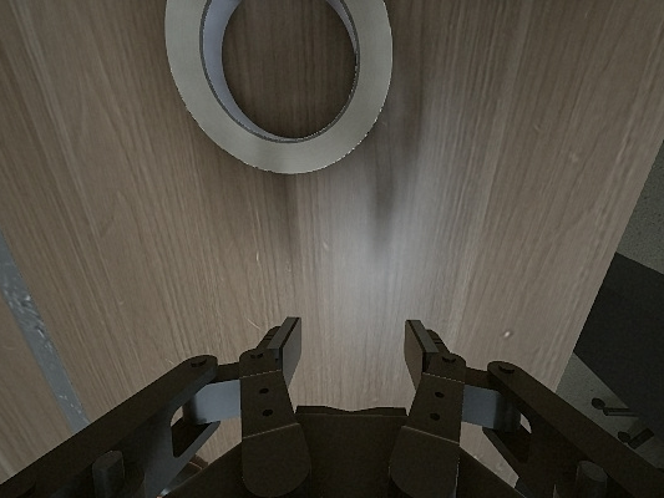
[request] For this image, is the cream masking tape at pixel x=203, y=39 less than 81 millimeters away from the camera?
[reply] No
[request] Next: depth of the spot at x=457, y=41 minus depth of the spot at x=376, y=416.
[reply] 87 millimeters, approximately.
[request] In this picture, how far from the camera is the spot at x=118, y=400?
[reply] Roughly 293 millimeters.
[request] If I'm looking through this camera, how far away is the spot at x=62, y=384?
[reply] That's 287 millimeters.
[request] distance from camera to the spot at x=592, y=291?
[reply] Close to 220 millimeters.
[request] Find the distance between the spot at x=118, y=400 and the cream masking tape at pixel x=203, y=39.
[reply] Looks like 316 millimeters.
